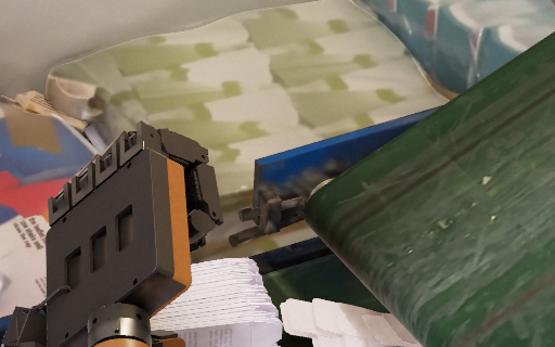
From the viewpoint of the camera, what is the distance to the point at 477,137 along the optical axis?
1909mm

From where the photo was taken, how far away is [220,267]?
5.898ft

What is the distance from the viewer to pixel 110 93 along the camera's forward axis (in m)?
2.665

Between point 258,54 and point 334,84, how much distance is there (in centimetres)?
11.8

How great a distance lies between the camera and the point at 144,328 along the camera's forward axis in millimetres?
1436

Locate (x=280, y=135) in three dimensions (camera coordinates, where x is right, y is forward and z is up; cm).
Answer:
(0.4, 263.1, 5.0)

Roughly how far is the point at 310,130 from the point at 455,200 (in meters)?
0.791

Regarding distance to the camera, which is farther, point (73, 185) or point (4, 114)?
point (4, 114)

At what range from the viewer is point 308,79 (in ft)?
8.943

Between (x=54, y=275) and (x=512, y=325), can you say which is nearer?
(x=54, y=275)

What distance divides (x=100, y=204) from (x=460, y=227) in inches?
17.49

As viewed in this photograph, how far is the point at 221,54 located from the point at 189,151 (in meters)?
1.233

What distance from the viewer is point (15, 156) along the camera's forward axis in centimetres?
255.9

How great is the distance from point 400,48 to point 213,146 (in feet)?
1.143

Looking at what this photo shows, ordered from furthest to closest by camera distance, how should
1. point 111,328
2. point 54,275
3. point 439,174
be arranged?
point 439,174
point 54,275
point 111,328

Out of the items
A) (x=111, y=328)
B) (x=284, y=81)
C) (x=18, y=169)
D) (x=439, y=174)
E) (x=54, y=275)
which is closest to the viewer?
(x=111, y=328)

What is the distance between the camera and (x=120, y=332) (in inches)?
55.96

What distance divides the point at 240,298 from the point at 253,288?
2.2cm

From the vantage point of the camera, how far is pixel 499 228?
71.74 inches

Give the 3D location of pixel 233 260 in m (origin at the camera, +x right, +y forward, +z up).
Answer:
(-0.039, 1.807, -0.078)

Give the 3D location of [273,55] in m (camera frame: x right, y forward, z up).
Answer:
(-0.005, 2.761, 0.161)

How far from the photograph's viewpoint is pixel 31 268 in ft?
7.853

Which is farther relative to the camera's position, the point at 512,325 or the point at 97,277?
the point at 512,325
